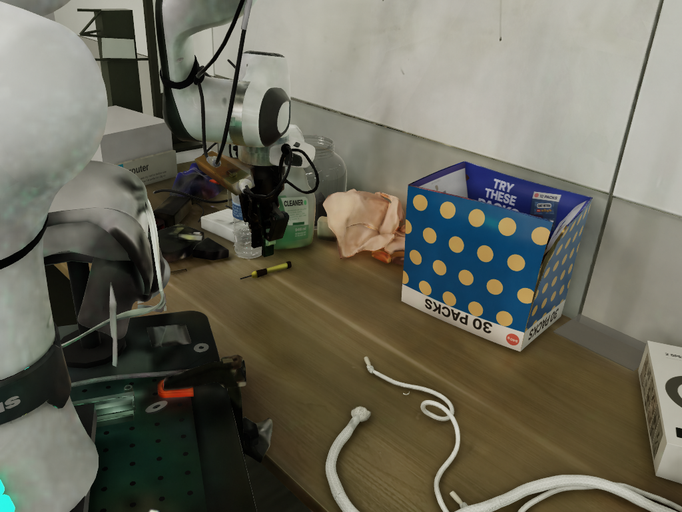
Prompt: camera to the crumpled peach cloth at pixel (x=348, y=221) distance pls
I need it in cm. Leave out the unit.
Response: 126.3

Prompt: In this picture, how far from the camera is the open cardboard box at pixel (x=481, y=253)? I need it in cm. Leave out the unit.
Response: 94.7

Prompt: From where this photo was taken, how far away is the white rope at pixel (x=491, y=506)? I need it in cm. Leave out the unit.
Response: 66.6

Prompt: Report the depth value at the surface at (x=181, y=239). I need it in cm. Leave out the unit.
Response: 123.8

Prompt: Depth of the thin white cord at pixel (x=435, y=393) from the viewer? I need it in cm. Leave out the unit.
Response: 85.2

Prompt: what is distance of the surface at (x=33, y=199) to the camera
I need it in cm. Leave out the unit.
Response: 35.6

